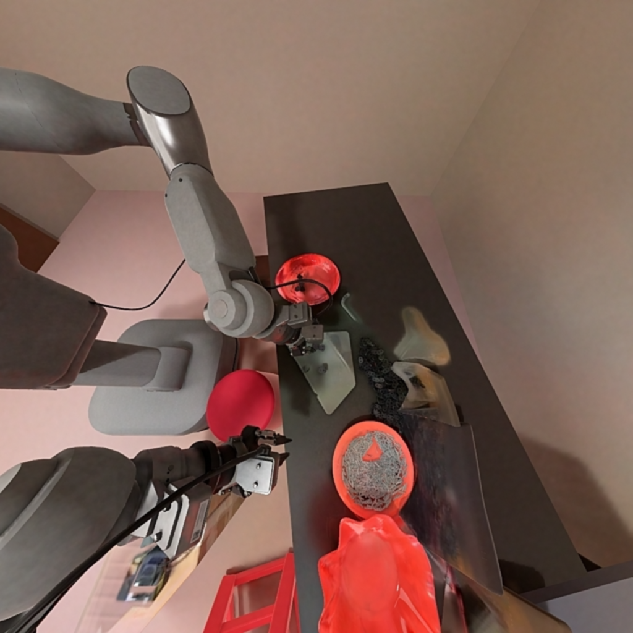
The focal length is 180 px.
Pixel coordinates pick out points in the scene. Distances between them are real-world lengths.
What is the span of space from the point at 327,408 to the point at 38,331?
0.619 m

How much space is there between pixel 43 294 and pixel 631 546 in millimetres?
1759

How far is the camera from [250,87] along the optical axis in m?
1.206

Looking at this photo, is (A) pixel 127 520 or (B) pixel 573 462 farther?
(B) pixel 573 462

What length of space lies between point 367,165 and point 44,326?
2.049 m

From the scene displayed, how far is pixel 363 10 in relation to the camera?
952 millimetres

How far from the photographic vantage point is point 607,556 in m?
0.653

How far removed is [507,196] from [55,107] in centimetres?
169.9

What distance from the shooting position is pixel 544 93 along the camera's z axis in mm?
882

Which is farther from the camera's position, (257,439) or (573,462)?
(573,462)

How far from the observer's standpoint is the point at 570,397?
762 mm

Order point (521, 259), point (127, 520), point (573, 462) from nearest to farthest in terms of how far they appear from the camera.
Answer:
point (127, 520)
point (573, 462)
point (521, 259)

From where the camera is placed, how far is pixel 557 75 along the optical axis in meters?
0.835

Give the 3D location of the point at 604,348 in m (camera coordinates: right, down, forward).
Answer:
(1.055, 0.116, 0.674)

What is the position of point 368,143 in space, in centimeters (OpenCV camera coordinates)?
(40.6, -136.4, 144.9)

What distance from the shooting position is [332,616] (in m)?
0.348

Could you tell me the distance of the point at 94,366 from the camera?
26.75 inches
